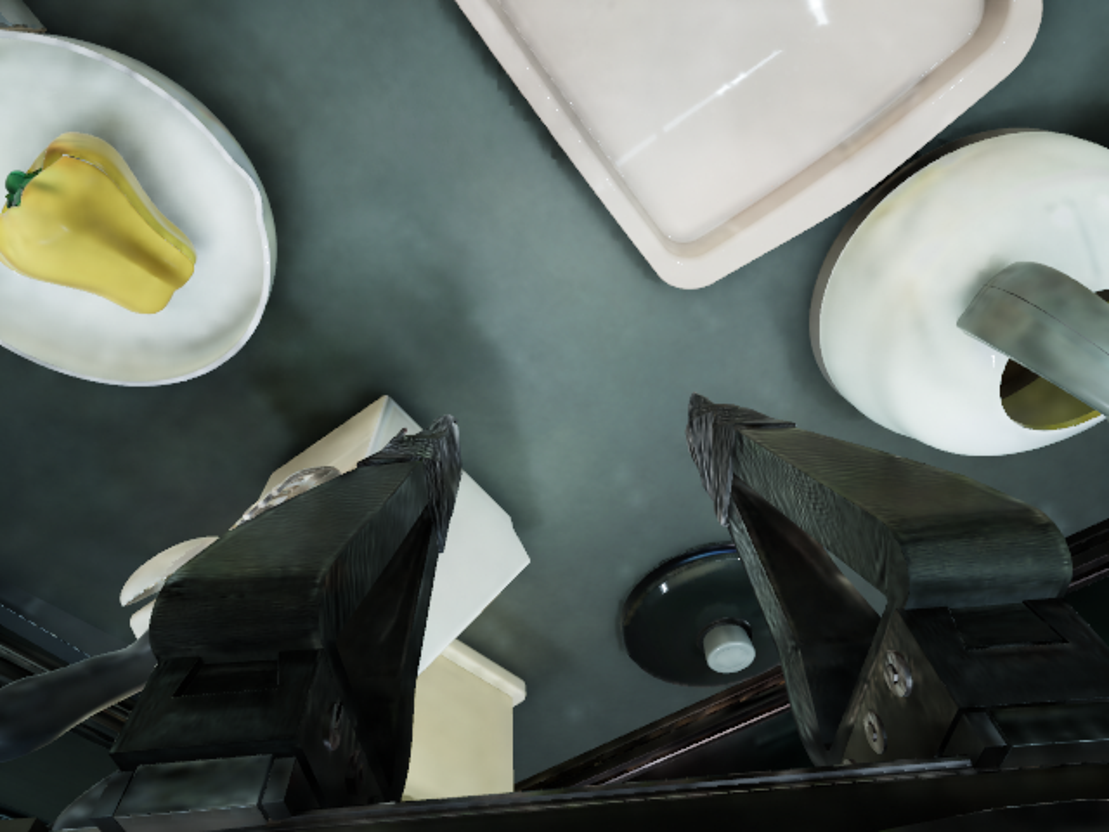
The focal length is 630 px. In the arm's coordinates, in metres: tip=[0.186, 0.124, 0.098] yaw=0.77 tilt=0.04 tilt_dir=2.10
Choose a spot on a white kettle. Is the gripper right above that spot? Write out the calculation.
White kettle: pixel (936, 253)
Where the gripper would land: (544, 258)
Offset right in the image ≈ 0.130 m
Offset up in the image ≈ 0.009 m
Image right, in the arm's axes = (cos(yaw), sin(yaw)) = (cos(0.77), sin(0.77)) = (0.718, 0.696)
Image up, in the arm's axes = (-sin(yaw), cos(yaw)) = (-0.696, 0.718)
Move = offset right × image right + offset up × image up = 0.130 × (0.718, 0.696) + 0.009 × (-0.696, 0.718) = (0.087, 0.097) m
Goal = tip + move = (0.186, 0.124) + (0.087, 0.097) = (0.273, 0.221) m
Distance to move = √(0.087² + 0.097²) = 0.130 m
Lined up (within 0.02 m)? 0.130 ≥ 0.02, so no
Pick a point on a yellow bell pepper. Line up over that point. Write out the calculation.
Yellow bell pepper: pixel (132, 243)
Where the gripper would land: (544, 258)
Offset right in the image ≈ -0.135 m
Offset up in the image ≈ 0.025 m
Image right, in the arm's axes = (cos(yaw), sin(yaw)) = (cos(0.77), sin(0.77)) = (0.718, 0.696)
Image up, in the arm's axes = (-sin(yaw), cos(yaw)) = (-0.696, 0.718)
Move = offset right × image right + offset up × image up = -0.135 × (0.718, 0.696) + 0.025 × (-0.696, 0.718) = (-0.114, -0.076) m
Goal = tip + move = (0.186, 0.124) + (-0.114, -0.076) = (0.072, 0.048) m
Distance to move = √((-0.114)² + (-0.076)²) = 0.137 m
Lined up before moving (within 0.02 m)? 0.137 ≥ 0.02, so no
